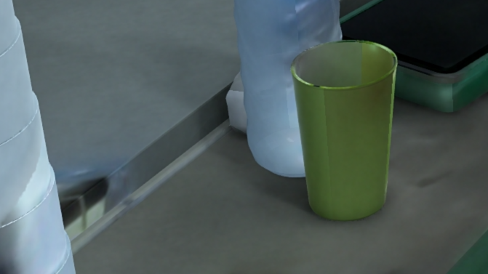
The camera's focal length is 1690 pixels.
Judging from the image, the green plastic cup is about 13 cm long.
The physical width of the green plastic cup comes out to 7 cm.
Seen from the camera, the green plastic cup lies at a depth of 118 cm.
